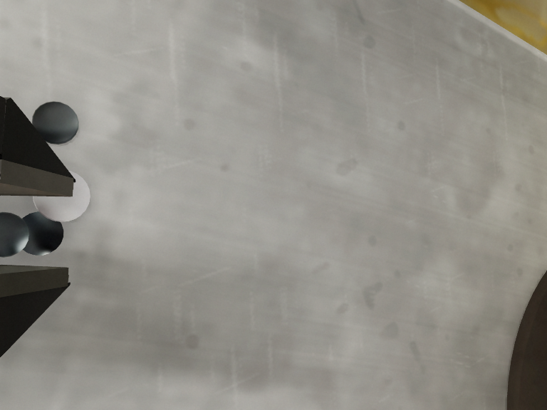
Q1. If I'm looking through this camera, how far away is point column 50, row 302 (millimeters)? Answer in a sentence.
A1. Relative to the camera, point column 50, row 302 sits at a depth of 148 millimeters.

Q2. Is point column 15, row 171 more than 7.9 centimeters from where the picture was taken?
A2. Yes.

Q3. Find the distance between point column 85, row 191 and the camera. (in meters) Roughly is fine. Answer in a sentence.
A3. The distance from the camera to point column 85, row 191 is 0.18 meters.

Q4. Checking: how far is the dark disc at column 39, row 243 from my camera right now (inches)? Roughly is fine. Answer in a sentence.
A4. From where the picture was taken, the dark disc at column 39, row 243 is about 7 inches away.

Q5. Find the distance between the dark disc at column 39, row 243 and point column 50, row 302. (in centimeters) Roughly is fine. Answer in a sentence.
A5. The estimated distance from point column 50, row 302 to the dark disc at column 39, row 243 is 3 centimeters.

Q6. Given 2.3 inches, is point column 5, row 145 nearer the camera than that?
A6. No.

